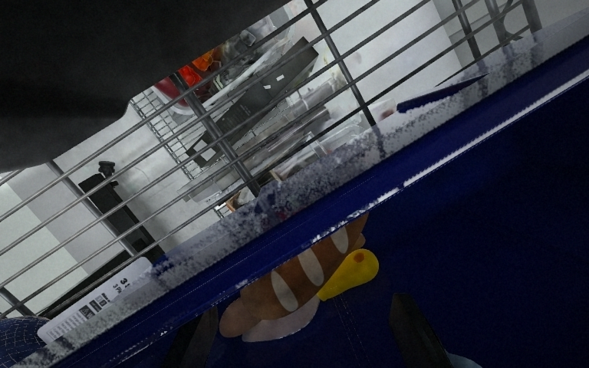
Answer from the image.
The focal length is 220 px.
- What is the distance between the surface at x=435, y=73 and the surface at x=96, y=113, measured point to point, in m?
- Roughly 1.124 meters.
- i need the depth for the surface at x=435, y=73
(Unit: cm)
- Its depth is about 90.9 centimeters.
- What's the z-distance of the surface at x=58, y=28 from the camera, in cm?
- Approximately 7.2 centimeters.
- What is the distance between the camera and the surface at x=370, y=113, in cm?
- Looks like 18.1 centimeters.
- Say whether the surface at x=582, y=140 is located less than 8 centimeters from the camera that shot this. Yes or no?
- No.
